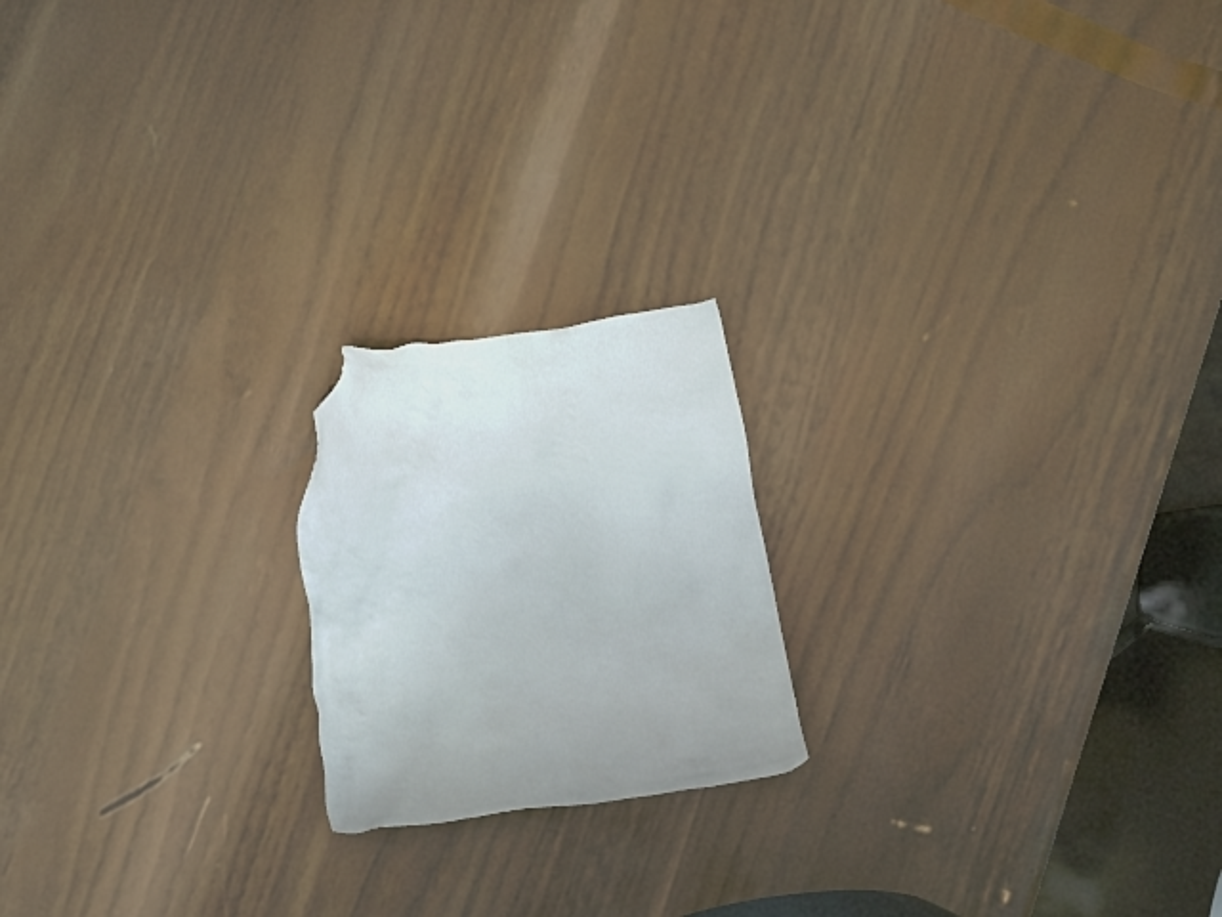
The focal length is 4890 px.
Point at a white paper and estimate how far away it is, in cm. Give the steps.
Position in the image: (596, 518)
Edge pixels: (509, 334), (570, 805)
Size in the image = √((570 − 509)² + (805 − 334)²) = 475 px
Actual size ≈ 15.4 cm
Depth = focal length × actual size ÷ size in the image = 4890 × 15.4 ÷ 475 = 158.5 cm
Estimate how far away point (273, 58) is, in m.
1.59
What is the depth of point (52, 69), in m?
1.59
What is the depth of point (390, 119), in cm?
158.4
